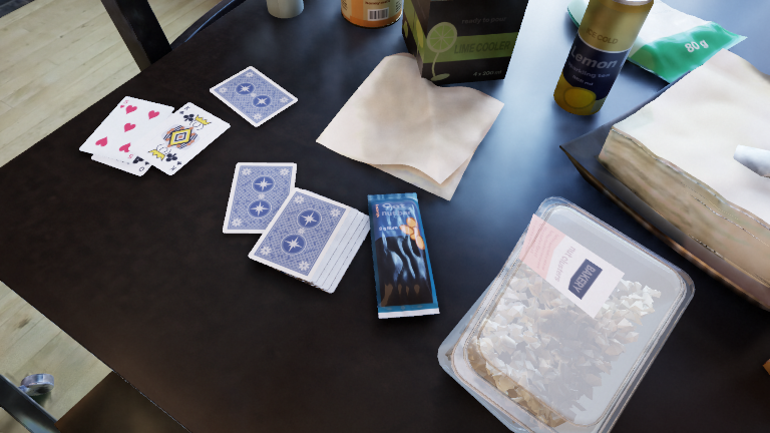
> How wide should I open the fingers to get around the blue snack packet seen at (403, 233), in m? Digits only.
0.050
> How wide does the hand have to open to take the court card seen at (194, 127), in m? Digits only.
0.087
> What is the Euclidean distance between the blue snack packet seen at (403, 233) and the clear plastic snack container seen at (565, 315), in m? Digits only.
0.163
